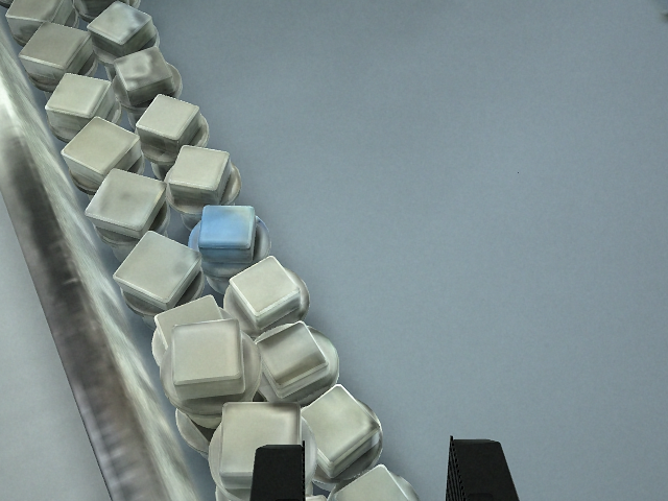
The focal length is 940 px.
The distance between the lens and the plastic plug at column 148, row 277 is 28.7 cm.
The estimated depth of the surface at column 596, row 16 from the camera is 38.4 cm.
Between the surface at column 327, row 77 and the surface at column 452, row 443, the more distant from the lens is the surface at column 327, row 77.
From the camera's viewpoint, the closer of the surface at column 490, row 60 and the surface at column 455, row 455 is the surface at column 455, row 455.
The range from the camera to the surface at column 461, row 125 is 35.5 cm.
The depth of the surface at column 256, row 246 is 30.3 cm.
